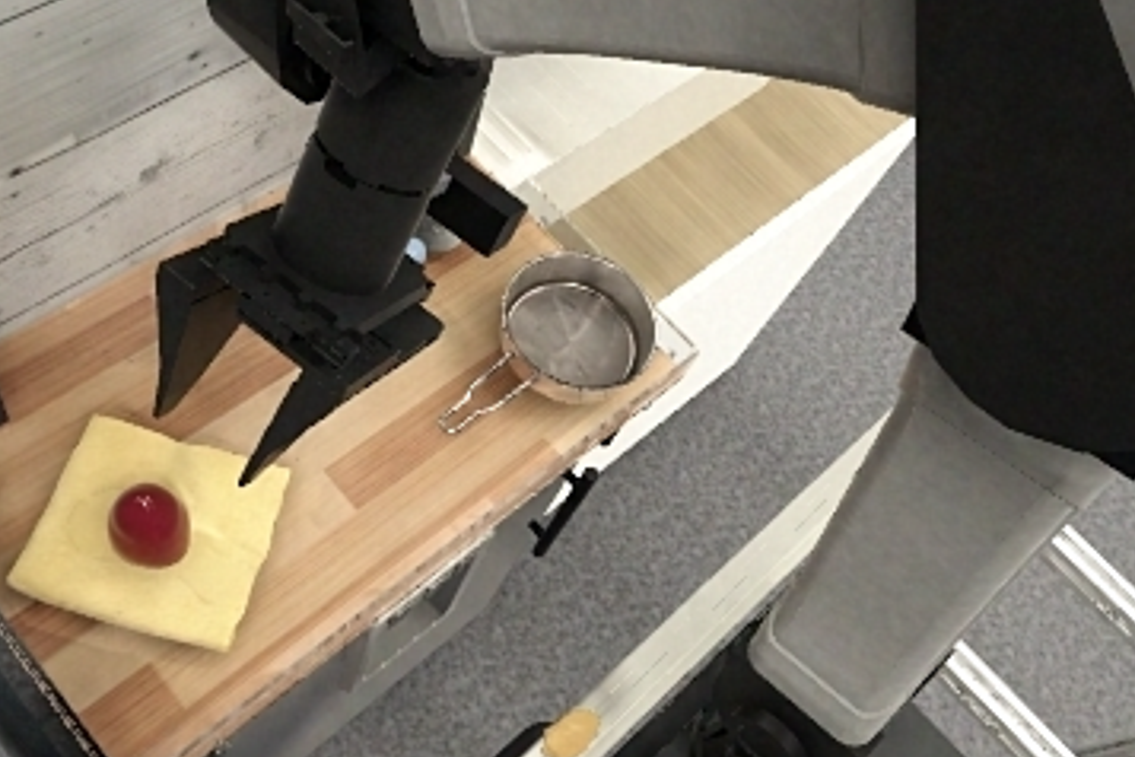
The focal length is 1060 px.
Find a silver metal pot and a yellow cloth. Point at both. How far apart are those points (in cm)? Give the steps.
Silver metal pot: at (564, 297), depth ≈ 68.0 cm
Yellow cloth: at (87, 580), depth ≈ 54.0 cm
Gap in the image plane ≈ 30.0 cm
Depth gap = 68.0 - 54.0 = 14.0 cm
Straight-line distance = sqrt(gap in the image plane^2 + depth gap^2) = sqrt(30.0^2 + 14.0^2) = 33.1 cm
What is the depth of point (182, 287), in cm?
46.2
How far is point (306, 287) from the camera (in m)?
0.455
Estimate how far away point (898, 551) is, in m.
0.330
